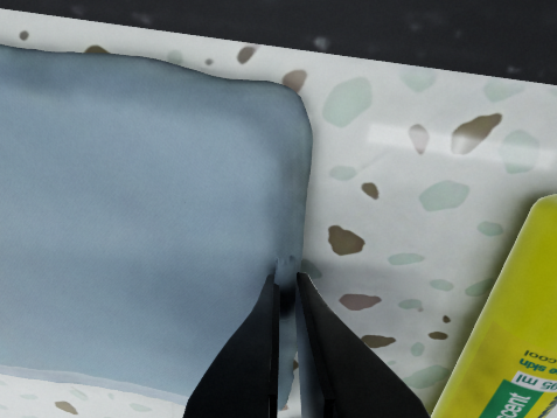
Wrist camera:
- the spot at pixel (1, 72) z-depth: 12.1 cm
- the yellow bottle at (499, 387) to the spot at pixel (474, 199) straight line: 8.5 cm
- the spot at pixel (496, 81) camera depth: 11.6 cm
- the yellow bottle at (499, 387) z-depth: 15.2 cm
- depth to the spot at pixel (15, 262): 17.2 cm
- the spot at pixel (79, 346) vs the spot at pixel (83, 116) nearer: the spot at pixel (83, 116)
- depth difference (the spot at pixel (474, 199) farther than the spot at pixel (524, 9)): 3.7 cm
